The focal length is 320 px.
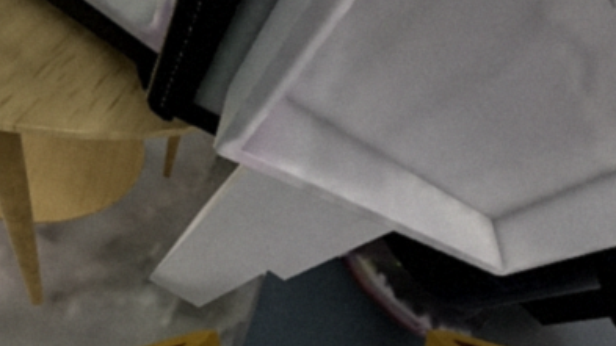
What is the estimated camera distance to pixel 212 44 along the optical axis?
0.207 m

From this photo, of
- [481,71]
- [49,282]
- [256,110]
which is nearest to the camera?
[256,110]

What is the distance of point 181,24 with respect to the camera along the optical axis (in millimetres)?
209

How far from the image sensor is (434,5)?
0.597 feet

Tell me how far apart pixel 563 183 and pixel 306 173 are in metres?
0.255

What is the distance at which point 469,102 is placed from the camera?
0.746ft

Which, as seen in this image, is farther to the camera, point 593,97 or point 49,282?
point 49,282

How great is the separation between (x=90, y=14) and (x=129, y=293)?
0.760m

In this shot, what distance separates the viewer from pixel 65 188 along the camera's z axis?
2.067 ft

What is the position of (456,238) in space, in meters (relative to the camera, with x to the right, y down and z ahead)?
(0.142, 0.065, 0.284)

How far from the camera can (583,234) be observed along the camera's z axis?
265 mm

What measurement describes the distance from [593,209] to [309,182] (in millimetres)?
264

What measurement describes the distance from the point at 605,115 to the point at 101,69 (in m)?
0.386

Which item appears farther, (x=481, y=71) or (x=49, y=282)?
(x=49, y=282)

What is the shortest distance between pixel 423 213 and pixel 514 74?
0.123m

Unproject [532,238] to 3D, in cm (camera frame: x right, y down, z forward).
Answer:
(22.8, 6.9, 30.0)

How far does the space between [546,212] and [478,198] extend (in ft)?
0.216

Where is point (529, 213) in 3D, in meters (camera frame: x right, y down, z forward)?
(0.232, 0.045, 0.314)

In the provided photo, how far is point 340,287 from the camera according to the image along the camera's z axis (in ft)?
3.942

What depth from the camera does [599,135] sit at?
0.240 m

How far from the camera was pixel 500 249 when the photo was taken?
12.66 inches

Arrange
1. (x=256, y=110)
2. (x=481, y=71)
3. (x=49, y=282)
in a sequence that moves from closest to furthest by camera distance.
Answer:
(x=256, y=110) < (x=481, y=71) < (x=49, y=282)
